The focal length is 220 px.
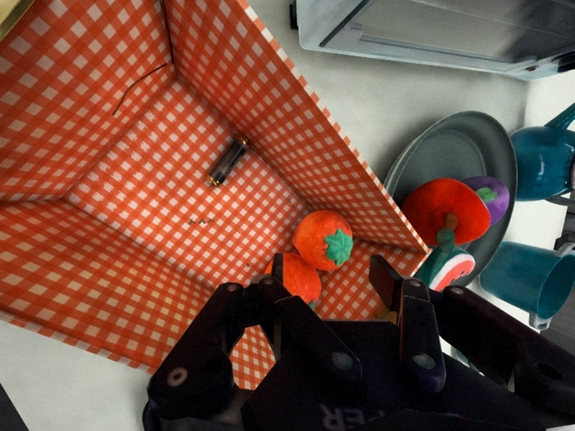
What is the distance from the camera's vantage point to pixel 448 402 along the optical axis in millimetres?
63

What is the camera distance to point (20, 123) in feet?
0.350

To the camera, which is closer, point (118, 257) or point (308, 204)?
point (118, 257)

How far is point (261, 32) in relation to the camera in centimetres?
10.7

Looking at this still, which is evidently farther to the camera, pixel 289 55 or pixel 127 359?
pixel 289 55

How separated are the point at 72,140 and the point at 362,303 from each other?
242mm

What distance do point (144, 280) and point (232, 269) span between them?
8.0 centimetres

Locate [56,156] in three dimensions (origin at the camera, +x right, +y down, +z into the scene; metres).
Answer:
(-0.141, -0.036, 0.135)

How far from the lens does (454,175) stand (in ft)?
1.050

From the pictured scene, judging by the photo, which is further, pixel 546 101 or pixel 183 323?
pixel 546 101

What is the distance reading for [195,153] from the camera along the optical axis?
0.627 ft

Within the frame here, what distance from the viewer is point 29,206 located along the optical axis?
13.9 cm

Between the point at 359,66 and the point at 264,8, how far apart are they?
0.356 feet

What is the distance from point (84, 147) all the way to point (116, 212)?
0.174 feet

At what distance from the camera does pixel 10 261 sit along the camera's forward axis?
0.359 feet

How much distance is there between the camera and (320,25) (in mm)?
153

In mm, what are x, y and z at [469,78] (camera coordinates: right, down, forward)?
(247, -186, 301)
